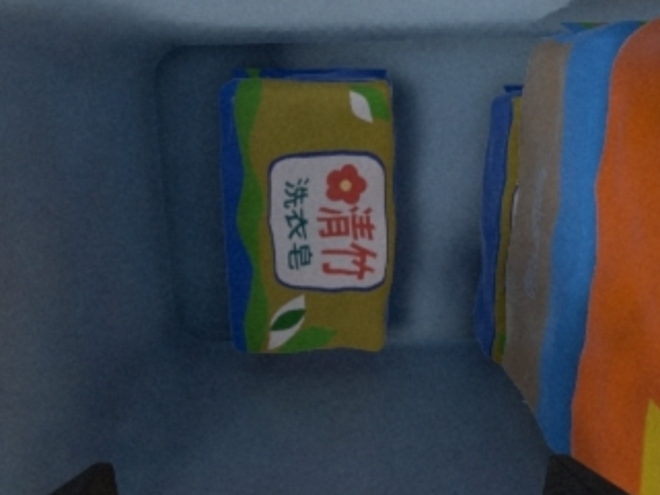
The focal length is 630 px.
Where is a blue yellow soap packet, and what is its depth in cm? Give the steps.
Position in the image: (278, 187)
Edges: (308, 70), (308, 349)
Span in the image = 349 − 70 = 279 px
Physical span ≈ 11.0 cm
Distance = focal length × physical span ÷ span in the image = 630 × 11.0 ÷ 279 = 24.8 cm
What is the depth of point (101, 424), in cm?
21.5
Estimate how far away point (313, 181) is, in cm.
23.9
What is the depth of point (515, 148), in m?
0.24
